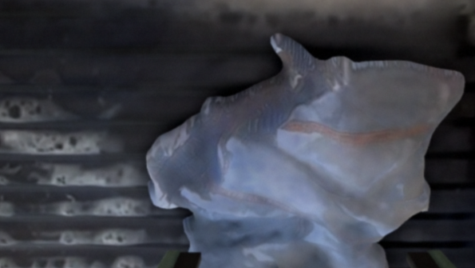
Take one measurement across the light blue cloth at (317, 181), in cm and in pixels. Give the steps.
Actual size ≈ 15.4 cm
Opposite edges: (151, 145), (428, 205)
Size in pixels = sqrt((428 - 151)^2 + (205 - 145)^2) = 283 px
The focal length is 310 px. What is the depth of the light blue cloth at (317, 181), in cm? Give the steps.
Distance = focal length * actual size / size in pixels = 310 * 15.4 / 283 = 16.9 cm
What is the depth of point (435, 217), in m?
0.199
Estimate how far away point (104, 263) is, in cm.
20.5
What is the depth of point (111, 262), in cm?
20.5
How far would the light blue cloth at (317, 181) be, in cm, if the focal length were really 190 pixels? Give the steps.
Distance = focal length * actual size / size in pixels = 190 * 15.4 / 283 = 10.3 cm
